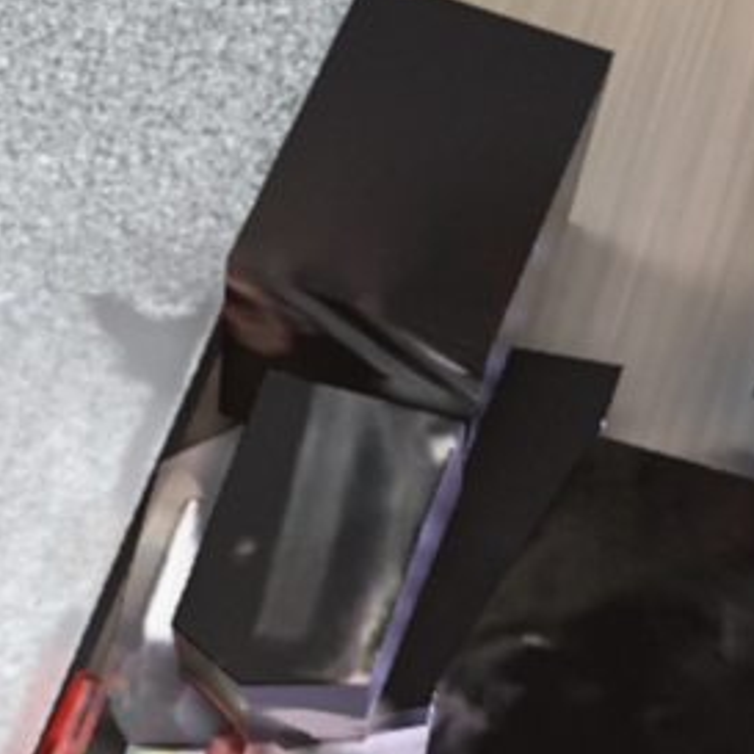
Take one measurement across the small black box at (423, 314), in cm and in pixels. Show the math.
True size ≈ 24.1 cm
Edge pixels: (280, 747), (521, 22)
Apparent size = sqrt((521 - 280)^2 + (747 - 22)^2) = 764 px
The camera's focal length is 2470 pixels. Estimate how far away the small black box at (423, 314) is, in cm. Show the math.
Distance from the camera = focal length * true size / apparent size = 2470 * 24.1 / 764 = 77.9 cm
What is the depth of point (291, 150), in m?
0.768
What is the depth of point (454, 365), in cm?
74.9
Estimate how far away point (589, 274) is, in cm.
86.8
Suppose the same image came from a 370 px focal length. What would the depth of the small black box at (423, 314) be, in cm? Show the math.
Distance from the camera = focal length * true size / apparent size = 370 * 24.1 / 764 = 11.7 cm
